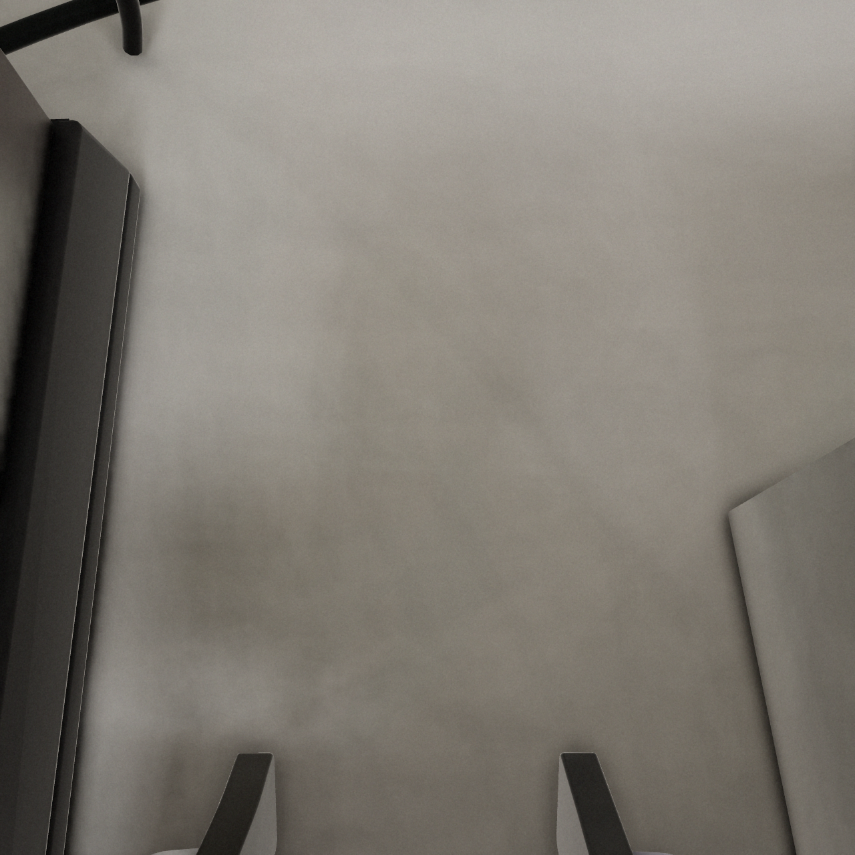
Only counting the approach direction, the surface at (232, 200) is forward of the fingertip plane by 3.9in.
Only counting the approach direction, the surface at (638, 428) is forward of the fingertip plane by 2.5in.
Only counting the approach direction, the surface at (343, 318) is forward of the fingertip plane by 3.2in.
Seen from the wrist camera, the surface at (232, 200) is offset from the fingertips by 2.3in to the left.
For the arm to point straight at the surface at (232, 200), its up/down shift in the gripper's own frame is 5.1in up.
The horizontal offset in the image from the tool tip to the surface at (638, 428) is 2.4in to the right.
